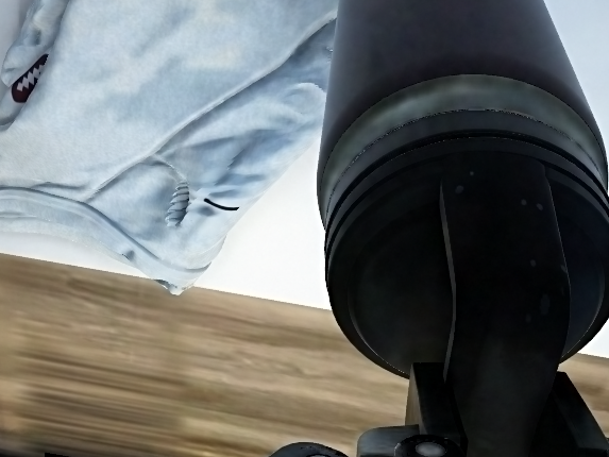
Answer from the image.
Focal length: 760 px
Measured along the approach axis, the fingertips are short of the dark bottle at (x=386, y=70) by 2.3 in.
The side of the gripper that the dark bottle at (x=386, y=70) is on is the left.
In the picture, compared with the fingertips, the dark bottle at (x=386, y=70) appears higher.
